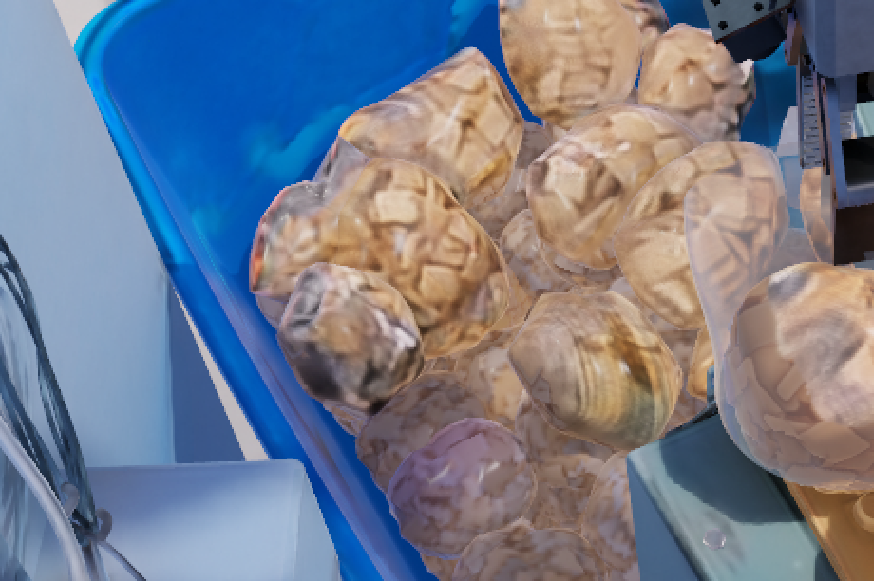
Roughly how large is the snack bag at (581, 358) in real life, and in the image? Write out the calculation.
Physical size ≈ 13.2 cm
Edges: (520, 328), (674, 405)
Size in the image = √((674 - 520)² + (405 - 328)²) = 172 px
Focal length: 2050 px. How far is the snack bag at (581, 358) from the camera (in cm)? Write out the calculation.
Depth = focal length · physical size / size in the image = 2050 · 13.2 / 172 = 157.3 cm
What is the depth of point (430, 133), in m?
1.78
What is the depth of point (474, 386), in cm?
172.5
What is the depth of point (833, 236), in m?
0.86
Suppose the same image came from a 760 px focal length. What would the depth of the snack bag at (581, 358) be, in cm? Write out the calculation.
Depth = focal length · physical size / size in the image = 760 · 13.2 / 172 = 58.3 cm
